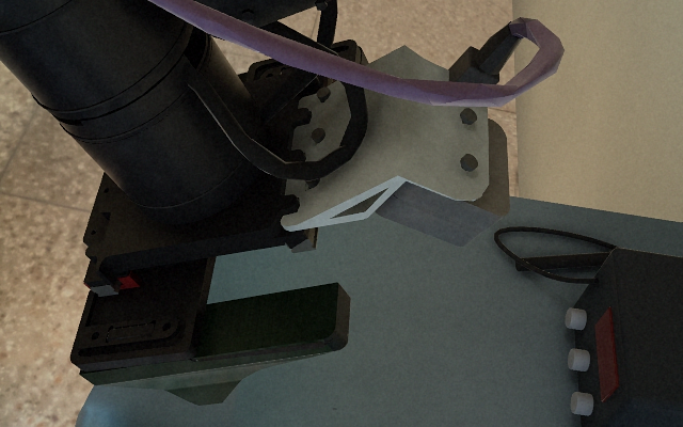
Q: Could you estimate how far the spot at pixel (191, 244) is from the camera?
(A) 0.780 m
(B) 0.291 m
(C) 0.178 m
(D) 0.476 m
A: B
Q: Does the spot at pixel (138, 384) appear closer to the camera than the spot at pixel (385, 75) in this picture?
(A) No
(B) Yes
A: A
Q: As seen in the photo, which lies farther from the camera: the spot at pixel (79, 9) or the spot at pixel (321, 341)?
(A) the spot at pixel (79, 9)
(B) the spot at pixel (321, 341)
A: B
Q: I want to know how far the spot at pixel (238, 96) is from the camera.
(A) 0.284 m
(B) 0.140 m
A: A
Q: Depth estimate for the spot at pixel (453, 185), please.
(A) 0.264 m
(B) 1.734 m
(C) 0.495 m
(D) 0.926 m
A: A
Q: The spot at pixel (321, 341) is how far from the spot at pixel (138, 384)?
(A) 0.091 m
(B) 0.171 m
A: A
